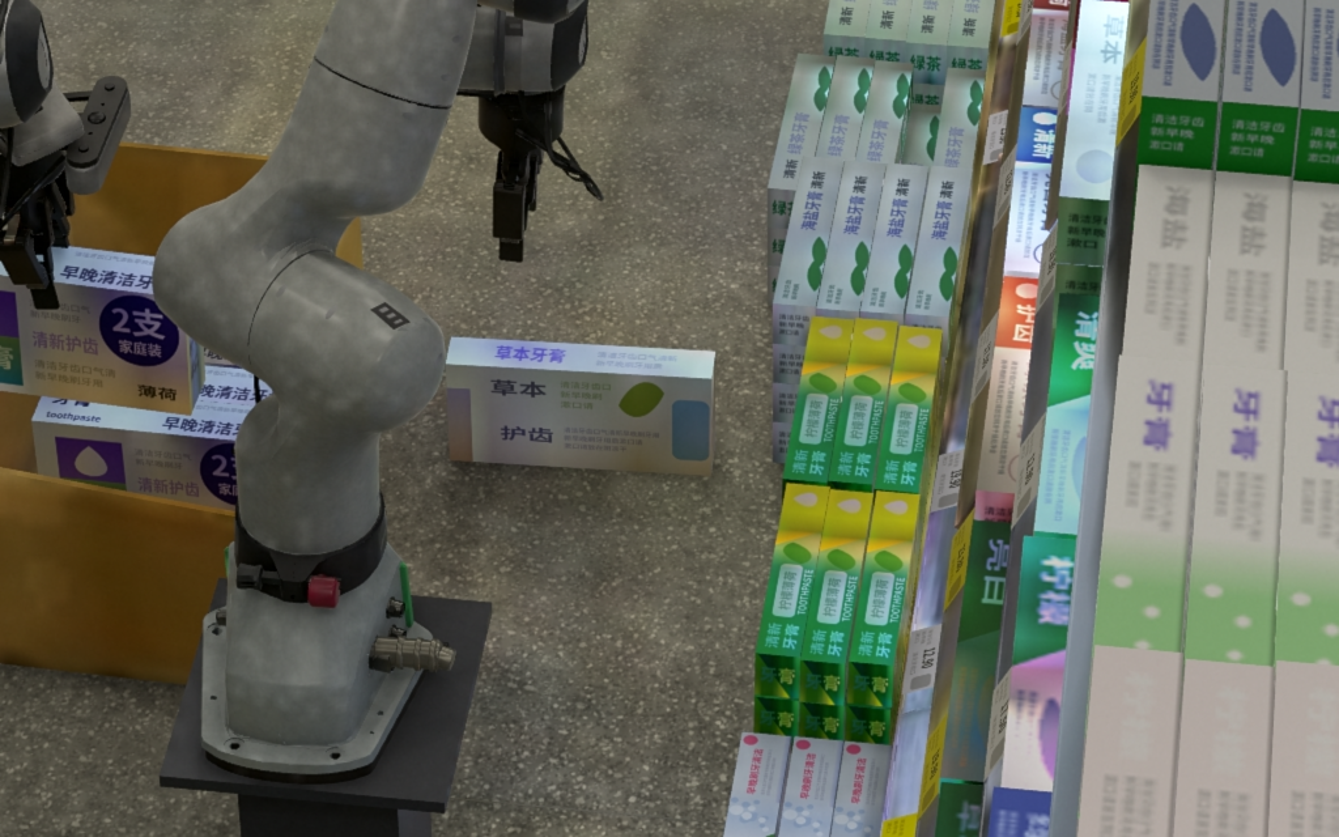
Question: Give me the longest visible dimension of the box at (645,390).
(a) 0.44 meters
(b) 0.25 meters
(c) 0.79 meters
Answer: (b)

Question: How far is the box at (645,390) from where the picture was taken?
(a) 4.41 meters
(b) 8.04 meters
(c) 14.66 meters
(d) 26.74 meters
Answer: (a)

